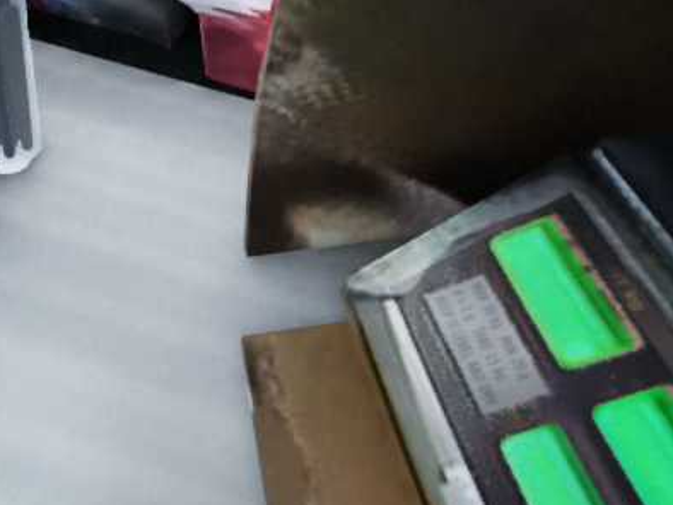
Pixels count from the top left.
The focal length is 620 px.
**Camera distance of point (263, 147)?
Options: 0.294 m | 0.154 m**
0.294 m

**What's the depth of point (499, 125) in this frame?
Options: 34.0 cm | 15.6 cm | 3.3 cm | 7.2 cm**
34.0 cm

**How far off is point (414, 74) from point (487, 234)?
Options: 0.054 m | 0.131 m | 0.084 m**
0.084 m

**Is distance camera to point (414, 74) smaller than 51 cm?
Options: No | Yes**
Yes

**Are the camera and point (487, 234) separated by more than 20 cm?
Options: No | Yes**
Yes

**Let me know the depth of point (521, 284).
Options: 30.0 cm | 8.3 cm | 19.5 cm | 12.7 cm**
30.0 cm

